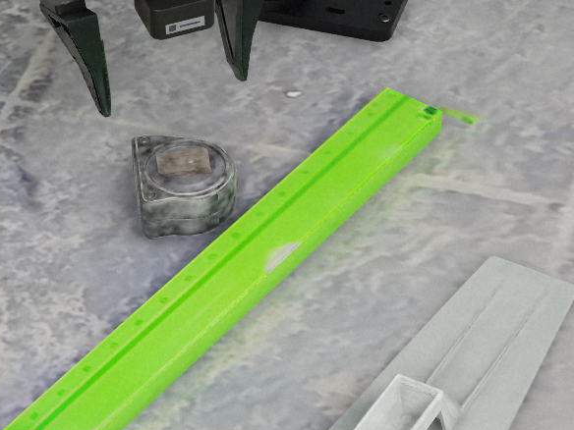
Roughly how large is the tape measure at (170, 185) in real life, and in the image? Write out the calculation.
Real span ≈ 6.8 cm
Endpoints: (135, 188), (237, 180)
Span in pixels = √((237 − 135)² + (188 − 180)²) = 102 px
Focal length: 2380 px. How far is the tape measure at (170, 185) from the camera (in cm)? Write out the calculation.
Distance from the camera = focal length × real span ÷ span in pixels = 2380 × 6.8 ÷ 102 = 158.7 cm
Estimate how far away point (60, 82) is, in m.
1.708
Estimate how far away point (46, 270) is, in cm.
156.2
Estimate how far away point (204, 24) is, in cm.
145.5
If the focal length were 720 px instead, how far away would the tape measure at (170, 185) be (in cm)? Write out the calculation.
Distance from the camera = focal length × real span ÷ span in pixels = 720 × 6.8 ÷ 102 = 48.0 cm
